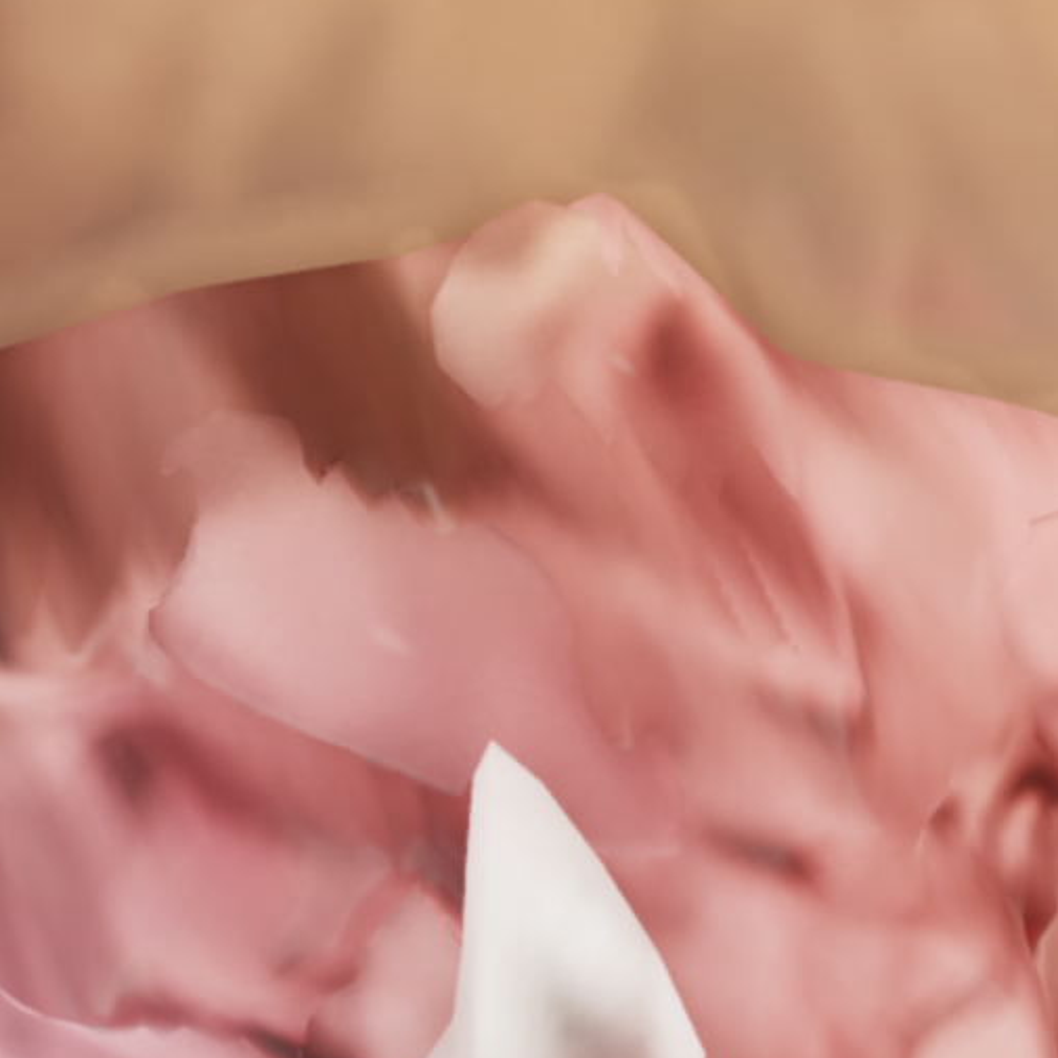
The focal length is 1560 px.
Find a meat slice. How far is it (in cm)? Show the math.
Pixel: (357, 631)
Opposite edges: (366, 762), (489, 522)
Size in the image = √((489 − 366)² + (762 − 522)²) = 270 px
True size ≈ 2.8 cm
Depth = focal length × true size / size in the image = 1560 × 2.8 / 270 = 16.2 cm
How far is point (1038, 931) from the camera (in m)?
0.17
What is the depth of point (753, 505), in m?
0.16
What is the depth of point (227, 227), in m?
0.19
